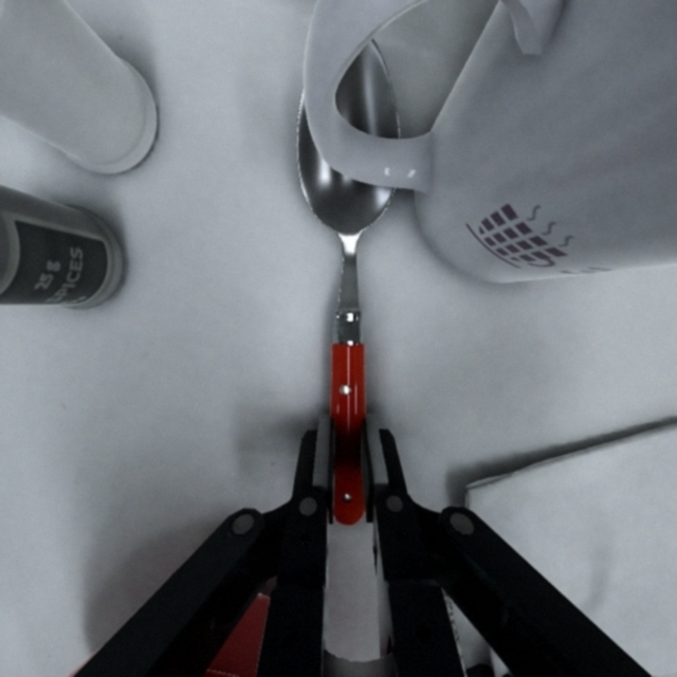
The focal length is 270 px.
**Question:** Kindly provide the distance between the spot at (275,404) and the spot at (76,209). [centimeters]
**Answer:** 11.7 cm.

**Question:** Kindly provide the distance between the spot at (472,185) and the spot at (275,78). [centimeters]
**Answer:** 9.7 cm.

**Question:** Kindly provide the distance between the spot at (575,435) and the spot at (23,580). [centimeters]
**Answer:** 29.4 cm.

